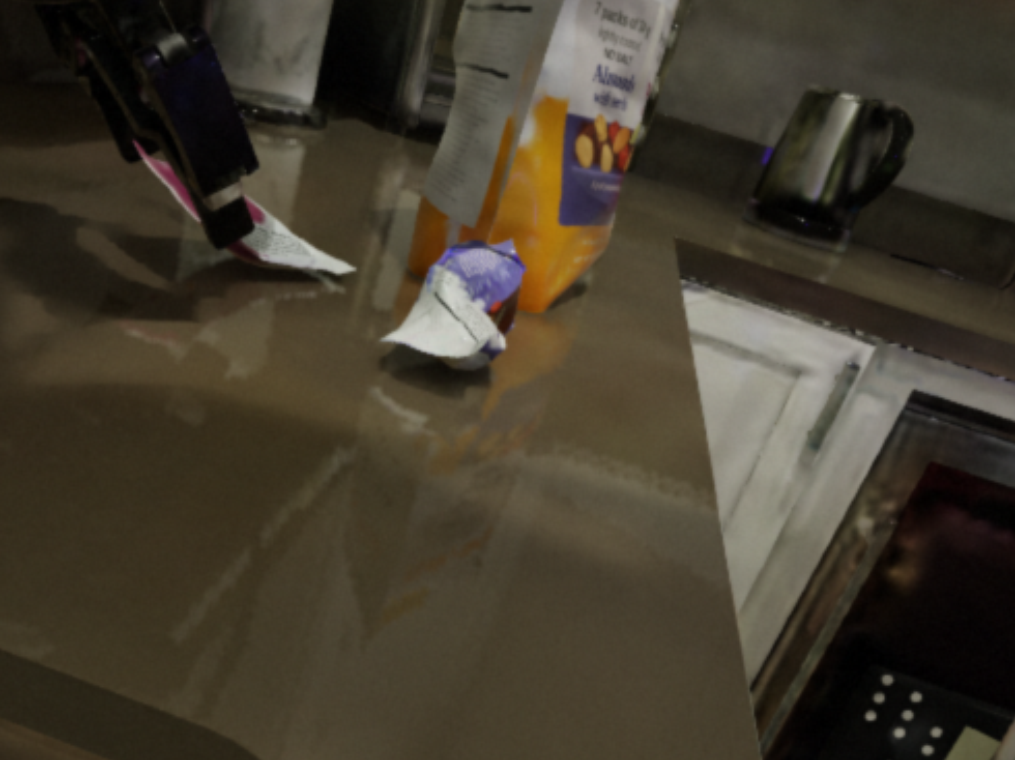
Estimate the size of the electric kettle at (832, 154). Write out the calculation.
True size ≈ 17.4 cm
Opposite edges: (784, 130), (891, 184)
Size in the image = √((891 − 784)² + (184 − 130)²) = 120 px
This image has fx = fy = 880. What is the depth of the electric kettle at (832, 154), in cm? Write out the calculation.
Distance from the camera = focal length × true size / size in the image = 880 × 17.4 / 120 = 127.6 cm
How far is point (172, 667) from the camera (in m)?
0.196
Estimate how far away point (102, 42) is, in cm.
34.7
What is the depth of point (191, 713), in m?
0.186
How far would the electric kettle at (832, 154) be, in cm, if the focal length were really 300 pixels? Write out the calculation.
Distance from the camera = focal length × true size / size in the image = 300 × 17.4 / 120 = 43.5 cm
